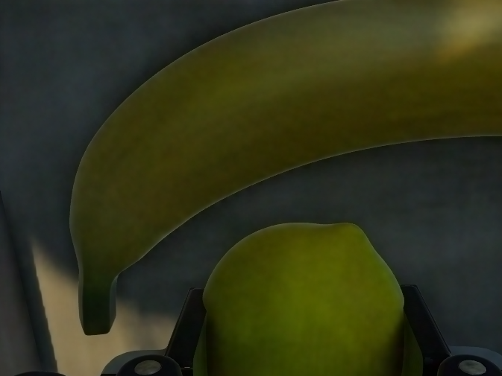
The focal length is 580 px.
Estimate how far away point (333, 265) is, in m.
0.13
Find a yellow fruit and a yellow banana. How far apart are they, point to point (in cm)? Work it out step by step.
Yellow fruit: at (286, 345), depth ~ 12.4 cm
Yellow banana: at (360, 73), depth ~ 12.9 cm
Difference across the image ~ 6.2 cm
Depth difference = 12.9 - 12.4 = 0.5 cm
Straight-line distance = sqrt(difference across the image**2 + depth difference**2) = sqrt(6.2**2 + 0.5**2) = 6.2 cm
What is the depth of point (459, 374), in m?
0.11
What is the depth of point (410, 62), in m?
0.13
